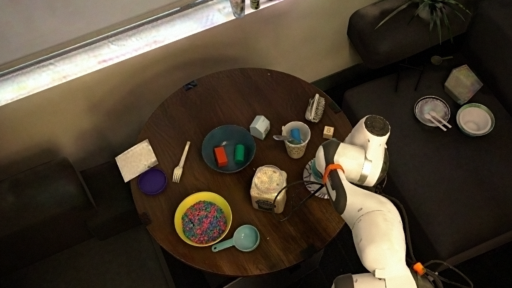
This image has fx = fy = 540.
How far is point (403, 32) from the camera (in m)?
2.60
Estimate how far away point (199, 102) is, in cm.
192.4
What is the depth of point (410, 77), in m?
2.77
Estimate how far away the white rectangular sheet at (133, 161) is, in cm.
179.1
